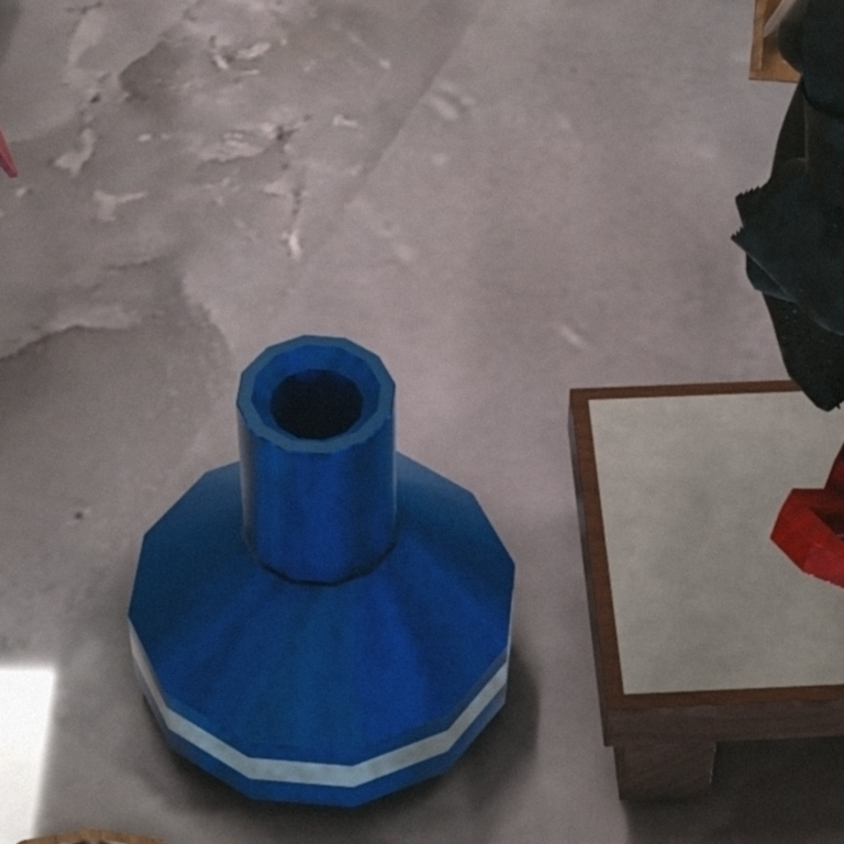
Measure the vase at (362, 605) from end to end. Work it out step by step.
Actual size ≈ 8.5 cm
Endpoints: (181, 497), (505, 691)
Apparent size = √((505 − 181)² + (691 − 497)²) = 378 px
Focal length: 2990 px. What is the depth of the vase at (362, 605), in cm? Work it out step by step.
Distance = focal length × actual size / apparent size = 2990 × 8.5 / 378 = 67.2 cm
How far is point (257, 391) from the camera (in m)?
0.61
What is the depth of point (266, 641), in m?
0.64
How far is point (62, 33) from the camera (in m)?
0.82
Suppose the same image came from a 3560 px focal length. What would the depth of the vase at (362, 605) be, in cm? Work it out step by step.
Distance = focal length × actual size / apparent size = 3560 × 8.5 / 378 = 80.1 cm
